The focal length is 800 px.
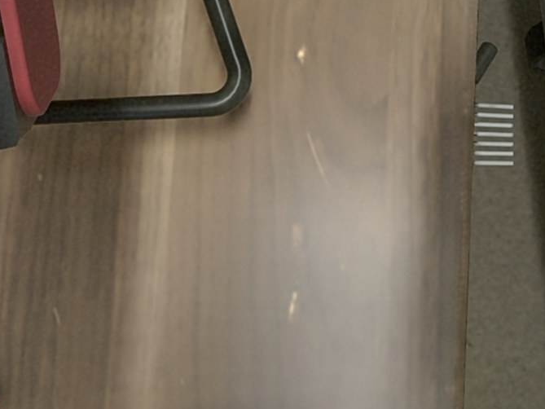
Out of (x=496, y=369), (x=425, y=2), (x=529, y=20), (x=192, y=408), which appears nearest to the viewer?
(x=192, y=408)

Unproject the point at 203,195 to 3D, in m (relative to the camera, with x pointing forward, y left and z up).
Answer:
(0.293, 0.025, 0.003)

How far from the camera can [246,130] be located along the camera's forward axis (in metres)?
0.30

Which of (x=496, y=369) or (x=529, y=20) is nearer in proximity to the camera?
(x=496, y=369)

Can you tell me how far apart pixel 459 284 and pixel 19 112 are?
18.8 cm

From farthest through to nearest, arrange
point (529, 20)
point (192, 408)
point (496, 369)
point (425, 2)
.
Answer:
point (529, 20) > point (496, 369) > point (425, 2) > point (192, 408)

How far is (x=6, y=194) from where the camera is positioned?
0.30 m

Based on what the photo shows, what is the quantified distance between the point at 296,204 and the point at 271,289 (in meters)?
0.03

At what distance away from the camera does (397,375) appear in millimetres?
280

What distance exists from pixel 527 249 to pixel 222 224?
94.5cm

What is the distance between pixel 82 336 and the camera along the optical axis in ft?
0.94

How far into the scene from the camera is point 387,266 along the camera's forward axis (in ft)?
0.94

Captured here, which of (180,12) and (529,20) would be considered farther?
(529,20)

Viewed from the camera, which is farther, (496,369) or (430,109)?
(496,369)

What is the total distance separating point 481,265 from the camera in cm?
114.9

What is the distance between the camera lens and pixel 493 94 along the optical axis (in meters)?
1.19

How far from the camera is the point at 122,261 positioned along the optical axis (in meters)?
0.29

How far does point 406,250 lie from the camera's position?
0.941 feet

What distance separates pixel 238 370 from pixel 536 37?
93.4 cm

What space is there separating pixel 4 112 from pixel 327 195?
0.17m

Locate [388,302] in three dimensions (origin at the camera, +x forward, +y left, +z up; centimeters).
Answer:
(28.4, -4.2, -3.5)

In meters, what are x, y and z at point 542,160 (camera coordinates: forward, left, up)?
(1.171, -0.400, 0.065)

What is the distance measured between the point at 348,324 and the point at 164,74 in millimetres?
115
